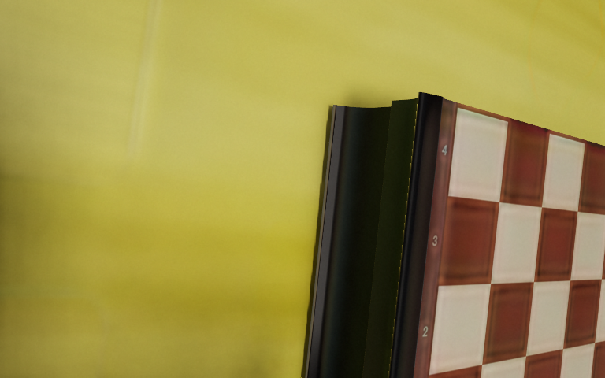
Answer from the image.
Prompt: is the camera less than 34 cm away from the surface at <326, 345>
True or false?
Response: True

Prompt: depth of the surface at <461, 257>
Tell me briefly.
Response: Somewhere near 17.2 cm.

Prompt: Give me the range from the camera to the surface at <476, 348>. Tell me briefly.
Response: 18.1 cm.

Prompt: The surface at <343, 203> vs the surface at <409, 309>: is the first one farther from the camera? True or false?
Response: True

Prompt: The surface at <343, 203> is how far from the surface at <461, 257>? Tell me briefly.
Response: I get 3.9 cm.

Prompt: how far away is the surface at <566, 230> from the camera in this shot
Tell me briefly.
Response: Around 21.2 cm.

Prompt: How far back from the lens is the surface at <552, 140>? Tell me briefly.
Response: The depth is 20.2 cm.

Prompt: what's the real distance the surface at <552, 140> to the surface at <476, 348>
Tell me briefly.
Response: 7.7 cm

